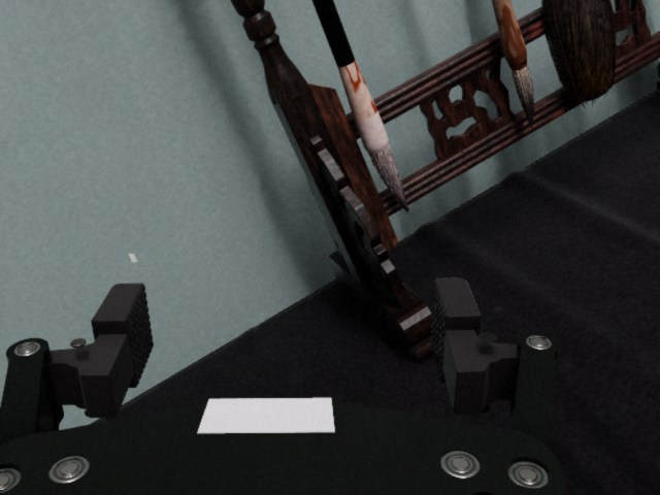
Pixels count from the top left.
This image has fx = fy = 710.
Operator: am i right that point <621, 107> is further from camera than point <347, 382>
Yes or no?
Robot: yes
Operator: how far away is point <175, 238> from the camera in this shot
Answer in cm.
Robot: 39.9
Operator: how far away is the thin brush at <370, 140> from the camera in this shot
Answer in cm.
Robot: 33.5
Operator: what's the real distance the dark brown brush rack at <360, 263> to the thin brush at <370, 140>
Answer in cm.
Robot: 6.6
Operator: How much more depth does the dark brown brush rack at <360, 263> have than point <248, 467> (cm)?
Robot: 25.6
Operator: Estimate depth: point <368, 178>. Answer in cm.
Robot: 35.5
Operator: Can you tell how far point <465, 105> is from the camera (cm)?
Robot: 36.4
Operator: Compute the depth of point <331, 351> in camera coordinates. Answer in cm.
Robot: 38.1
